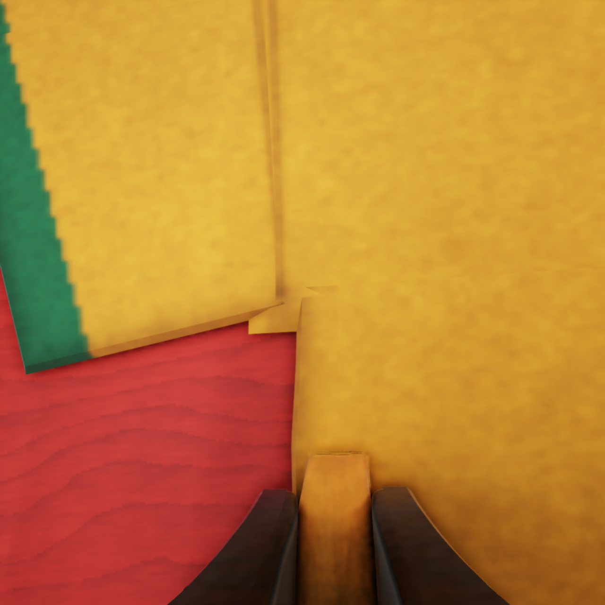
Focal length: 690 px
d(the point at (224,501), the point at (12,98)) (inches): 4
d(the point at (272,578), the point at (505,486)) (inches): 2
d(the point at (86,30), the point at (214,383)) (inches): 3
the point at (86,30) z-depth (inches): 6
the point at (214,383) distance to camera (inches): 5
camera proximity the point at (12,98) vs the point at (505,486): point at (505,486)
